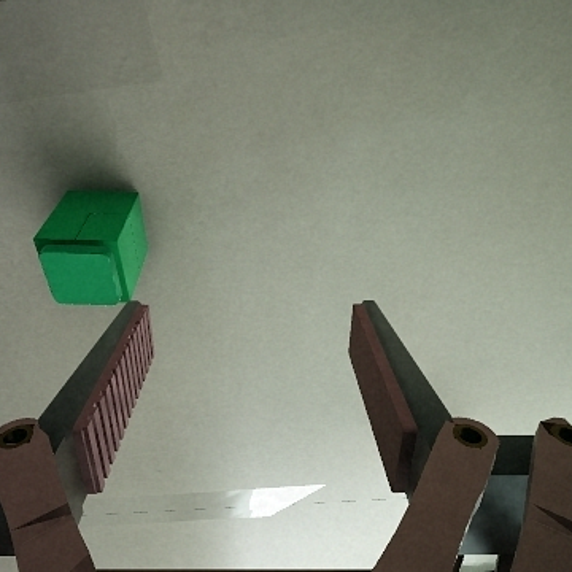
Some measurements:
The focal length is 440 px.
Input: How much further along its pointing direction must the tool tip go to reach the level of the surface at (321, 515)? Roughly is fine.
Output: Approx. 14 centimeters.
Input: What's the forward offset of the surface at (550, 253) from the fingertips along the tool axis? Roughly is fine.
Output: Around 7 centimeters forward.
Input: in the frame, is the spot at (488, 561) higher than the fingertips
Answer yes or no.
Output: No.
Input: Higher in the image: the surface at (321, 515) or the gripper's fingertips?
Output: In the image, the gripper's fingertips appear higher than the surface at (321, 515).
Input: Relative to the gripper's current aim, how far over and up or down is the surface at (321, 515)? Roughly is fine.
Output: The move is 6 centimeters to the right and 29 centimeters down.
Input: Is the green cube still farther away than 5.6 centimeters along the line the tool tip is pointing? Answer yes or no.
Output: No
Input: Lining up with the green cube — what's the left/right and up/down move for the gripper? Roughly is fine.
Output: 6 centimeters to the left and 2 centimeters up.
